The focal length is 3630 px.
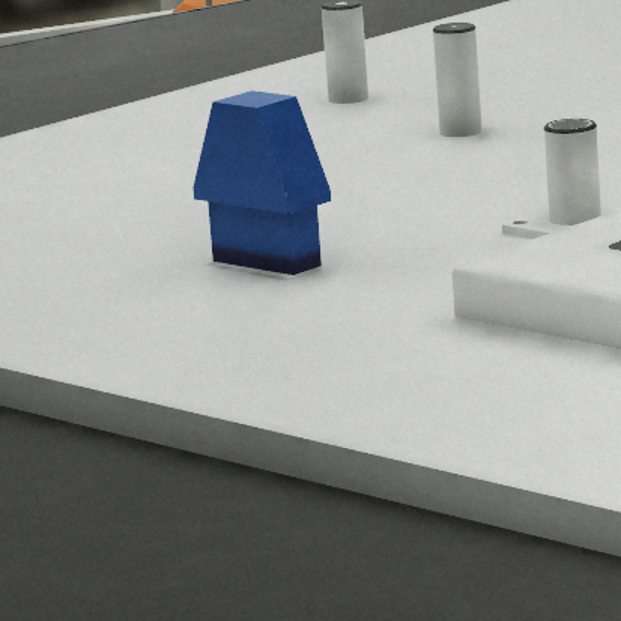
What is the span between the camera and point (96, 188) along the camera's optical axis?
62.7 centimetres

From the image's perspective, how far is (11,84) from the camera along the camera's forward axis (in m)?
0.75

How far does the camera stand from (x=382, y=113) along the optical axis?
66.8cm

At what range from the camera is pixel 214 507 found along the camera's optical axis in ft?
1.56

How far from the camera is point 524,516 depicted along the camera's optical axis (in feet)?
1.49

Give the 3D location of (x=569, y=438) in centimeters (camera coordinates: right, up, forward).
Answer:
(3.4, -1.7, 47.1)

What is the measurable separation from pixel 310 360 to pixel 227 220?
5.8 centimetres

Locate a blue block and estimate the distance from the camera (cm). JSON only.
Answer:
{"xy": [256, 169], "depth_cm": 55.8}

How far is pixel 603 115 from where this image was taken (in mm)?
653

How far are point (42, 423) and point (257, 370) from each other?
0.03m

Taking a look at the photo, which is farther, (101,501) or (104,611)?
(101,501)

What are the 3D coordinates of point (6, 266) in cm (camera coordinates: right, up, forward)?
(-4.8, 0.7, 57.9)

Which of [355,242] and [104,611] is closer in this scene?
[104,611]

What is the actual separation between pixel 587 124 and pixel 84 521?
0.14 m

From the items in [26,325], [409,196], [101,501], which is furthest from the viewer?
[409,196]

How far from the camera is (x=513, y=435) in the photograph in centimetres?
47.4

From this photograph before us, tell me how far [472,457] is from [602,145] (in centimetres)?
17.4

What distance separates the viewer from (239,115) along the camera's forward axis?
55.8 cm
